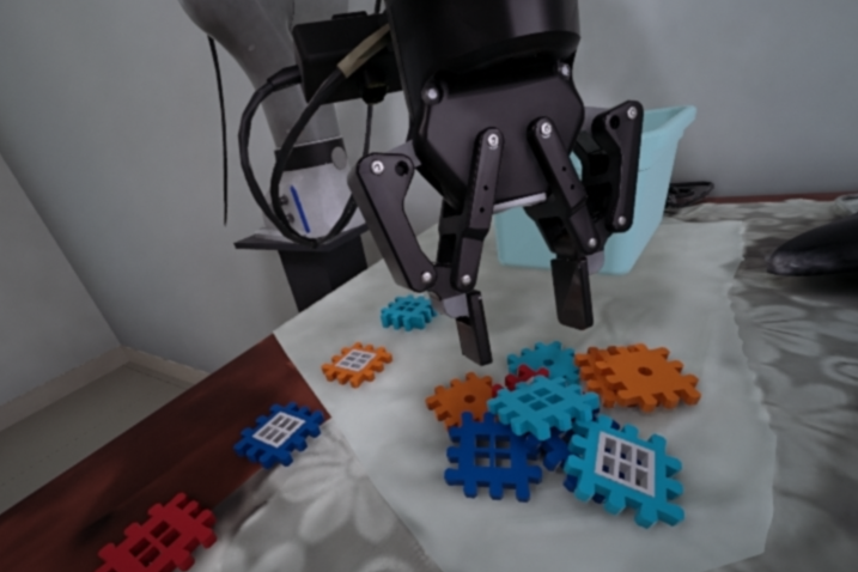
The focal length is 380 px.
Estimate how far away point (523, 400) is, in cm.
21.7
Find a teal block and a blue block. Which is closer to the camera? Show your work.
Teal block: pixel (537, 408), depth ≈ 20.8 cm
Blue block: pixel (265, 448), depth ≈ 23.6 cm
Depths: 20.8 < 23.6
Answer: teal block
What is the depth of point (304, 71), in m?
0.203
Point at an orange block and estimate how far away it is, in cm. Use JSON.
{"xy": [636, 378], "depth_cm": 22.2}
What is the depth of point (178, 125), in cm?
103.9
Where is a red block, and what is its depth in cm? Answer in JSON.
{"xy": [195, 523], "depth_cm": 19.6}
